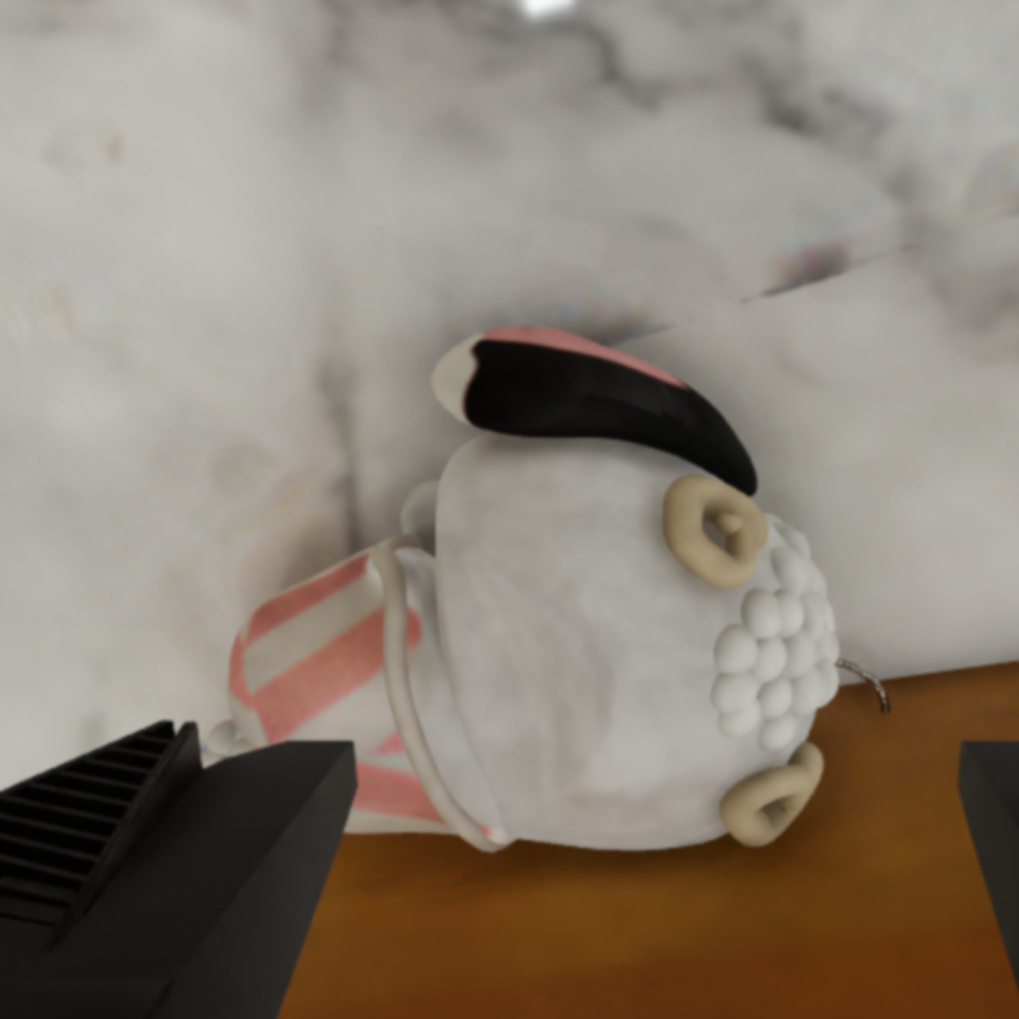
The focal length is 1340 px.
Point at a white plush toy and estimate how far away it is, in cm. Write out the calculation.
Pixel: (555, 654)
Endpoints: (442, 833), (737, 437)
Apparent size = √((737 - 442)² + (833 - 437)²) = 494 px
Real size ≈ 9.1 cm
Depth = focal length · real size / apparent size = 1340 · 9.1 / 494 = 24.7 cm
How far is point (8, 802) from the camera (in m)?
0.15
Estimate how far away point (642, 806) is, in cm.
24.5
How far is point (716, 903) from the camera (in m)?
0.25
